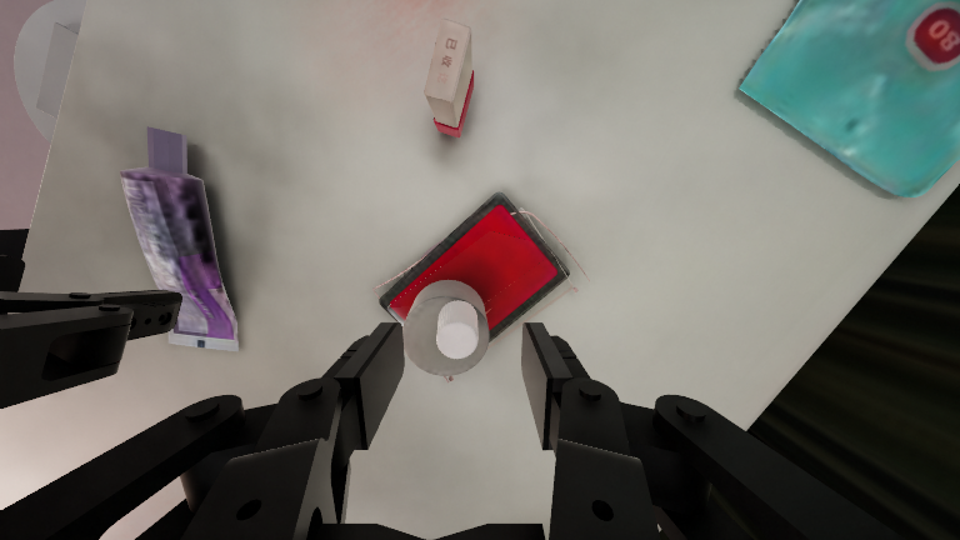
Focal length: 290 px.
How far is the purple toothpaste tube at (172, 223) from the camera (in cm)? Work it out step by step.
Actual size: about 15.9 cm
Edge pixels: (148, 126), (203, 347)
Size in the image = sqrt((203 - 148)^2 + (347 - 126)^2) = 228 px
Depth = focal length * actual size / size in the image = 290 * 15.9 / 228 = 20.2 cm
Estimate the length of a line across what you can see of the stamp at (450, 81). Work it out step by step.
Actual size: about 6.5 cm
Edge pixels: (439, 131), (463, 25)
Size in the image = sqrt((463 - 439)^2 + (131 - 25)^2) = 109 px
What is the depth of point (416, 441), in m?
0.254
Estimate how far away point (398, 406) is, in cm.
24.6
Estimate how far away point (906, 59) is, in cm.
17.8
